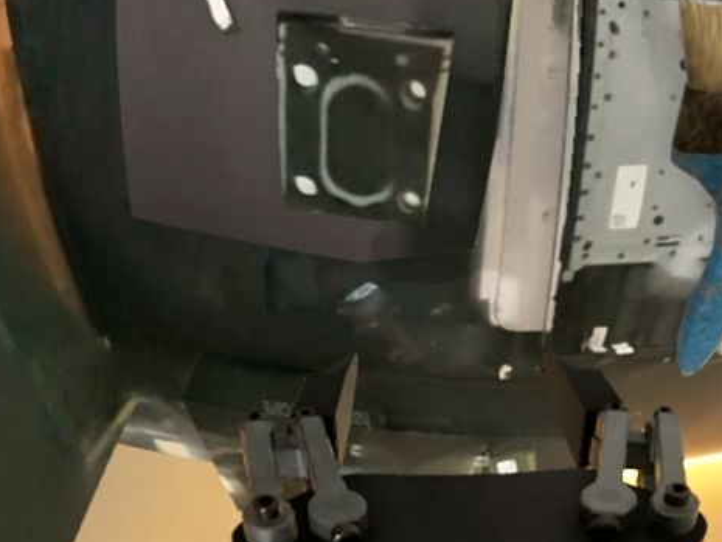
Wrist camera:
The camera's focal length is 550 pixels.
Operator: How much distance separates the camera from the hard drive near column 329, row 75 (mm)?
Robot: 211 mm or so.
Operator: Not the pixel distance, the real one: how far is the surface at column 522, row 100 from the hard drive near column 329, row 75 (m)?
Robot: Just about 0.083 m.
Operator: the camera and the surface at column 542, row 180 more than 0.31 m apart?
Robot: no
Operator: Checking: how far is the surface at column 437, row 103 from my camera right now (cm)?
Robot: The camera is 21.4 cm from the surface at column 437, row 103.
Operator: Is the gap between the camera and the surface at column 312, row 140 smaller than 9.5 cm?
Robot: no
